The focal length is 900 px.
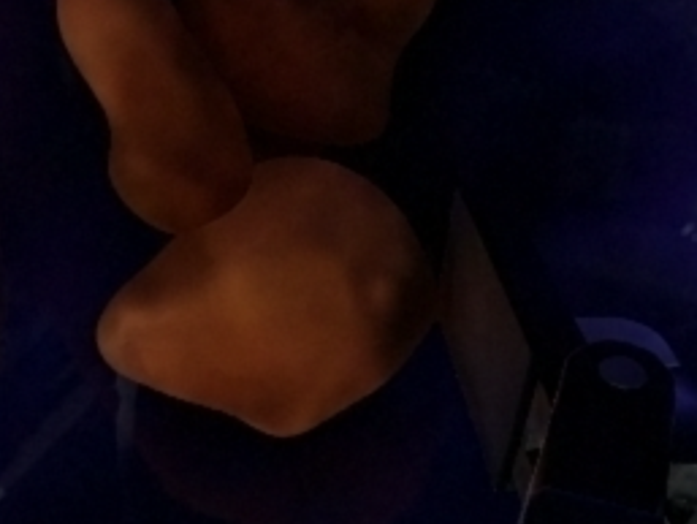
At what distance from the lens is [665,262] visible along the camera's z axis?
0.474ft

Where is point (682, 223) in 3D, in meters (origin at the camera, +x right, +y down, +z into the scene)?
(0.055, -0.005, 0.141)

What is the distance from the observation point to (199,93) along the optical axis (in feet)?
0.36

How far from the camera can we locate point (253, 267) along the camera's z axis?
0.12 meters

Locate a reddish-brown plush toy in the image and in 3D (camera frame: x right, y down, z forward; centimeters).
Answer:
[299,256], at (-0.6, -0.1, 11.5)

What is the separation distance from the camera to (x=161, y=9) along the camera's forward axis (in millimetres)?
105

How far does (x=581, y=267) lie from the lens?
0.15 meters

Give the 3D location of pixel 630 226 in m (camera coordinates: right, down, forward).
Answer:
(0.047, -0.005, 0.144)

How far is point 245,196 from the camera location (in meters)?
0.12

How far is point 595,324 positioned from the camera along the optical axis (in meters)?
0.10

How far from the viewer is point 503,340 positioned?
10.3cm
